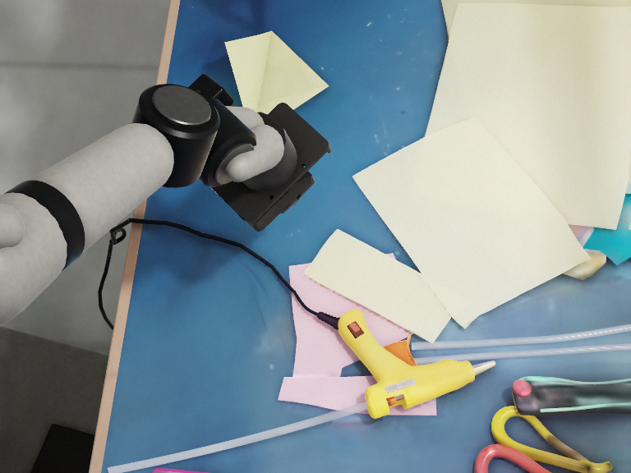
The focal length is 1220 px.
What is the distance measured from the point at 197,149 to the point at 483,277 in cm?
40.1

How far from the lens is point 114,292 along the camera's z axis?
2.086 m

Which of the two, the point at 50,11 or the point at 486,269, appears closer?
the point at 486,269

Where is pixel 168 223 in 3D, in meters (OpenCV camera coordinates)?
(-0.151, -0.013, 1.249)

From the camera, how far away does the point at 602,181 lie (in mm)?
1251

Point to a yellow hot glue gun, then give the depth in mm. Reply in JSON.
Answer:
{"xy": [398, 378], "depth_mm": 1133}

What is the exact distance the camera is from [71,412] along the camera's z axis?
177.0 centimetres

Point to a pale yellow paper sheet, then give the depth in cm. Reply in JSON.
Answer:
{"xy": [401, 296], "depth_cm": 120.3}

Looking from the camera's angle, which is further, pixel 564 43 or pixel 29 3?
pixel 29 3

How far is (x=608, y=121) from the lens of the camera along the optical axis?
128.9cm

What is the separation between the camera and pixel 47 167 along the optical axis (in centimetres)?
222.8

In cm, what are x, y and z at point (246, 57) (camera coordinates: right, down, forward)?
(-7.6, -19.5, 133.3)

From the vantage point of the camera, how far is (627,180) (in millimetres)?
1249

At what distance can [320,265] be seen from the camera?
1226 mm

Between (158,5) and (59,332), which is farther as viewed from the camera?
(158,5)

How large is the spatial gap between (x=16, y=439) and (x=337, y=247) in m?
0.742

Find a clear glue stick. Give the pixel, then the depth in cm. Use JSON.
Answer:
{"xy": [481, 342], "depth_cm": 117.1}

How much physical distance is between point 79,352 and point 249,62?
67.1cm

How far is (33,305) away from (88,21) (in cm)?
63.4

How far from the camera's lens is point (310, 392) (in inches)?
45.52
